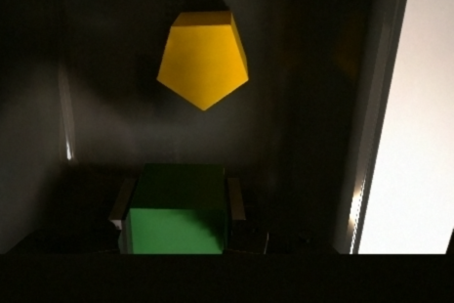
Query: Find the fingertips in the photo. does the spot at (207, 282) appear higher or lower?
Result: In the photo, the spot at (207, 282) appears lower than the fingertips.
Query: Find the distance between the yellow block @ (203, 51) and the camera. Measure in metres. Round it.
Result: The camera is separated from the yellow block @ (203, 51) by 0.19 m.
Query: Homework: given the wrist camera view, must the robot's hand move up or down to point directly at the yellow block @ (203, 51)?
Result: In the camera picture, the jaws need to travel toward the yellow block @ (203, 51) by going up.
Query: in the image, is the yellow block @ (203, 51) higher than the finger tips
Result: Yes.
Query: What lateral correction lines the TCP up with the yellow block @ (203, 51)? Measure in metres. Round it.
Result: Taken left-right from the claw, the yellow block @ (203, 51) is located 0.01 m to the right.
